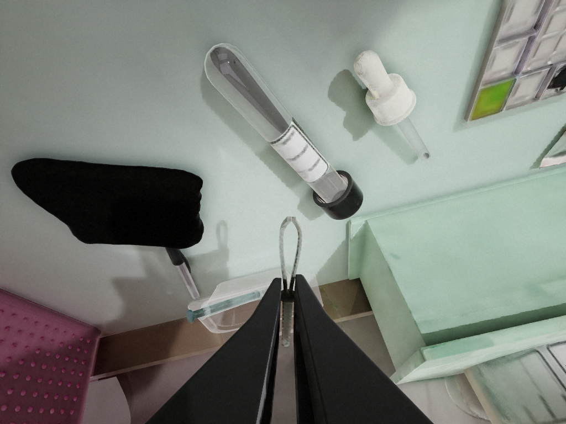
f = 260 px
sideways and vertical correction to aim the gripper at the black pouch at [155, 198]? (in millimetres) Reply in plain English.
Go 85 mm to the left and 12 mm up.
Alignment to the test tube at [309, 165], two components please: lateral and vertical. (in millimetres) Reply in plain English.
That's 12 mm to the right and 33 mm up.
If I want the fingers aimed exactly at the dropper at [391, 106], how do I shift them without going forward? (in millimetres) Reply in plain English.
Roughly 53 mm to the right and 67 mm up.
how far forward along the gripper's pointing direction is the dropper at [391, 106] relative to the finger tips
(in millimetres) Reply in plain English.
63 mm.
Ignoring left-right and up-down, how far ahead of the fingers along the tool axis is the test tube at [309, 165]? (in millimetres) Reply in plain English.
67 mm in the pointing direction.
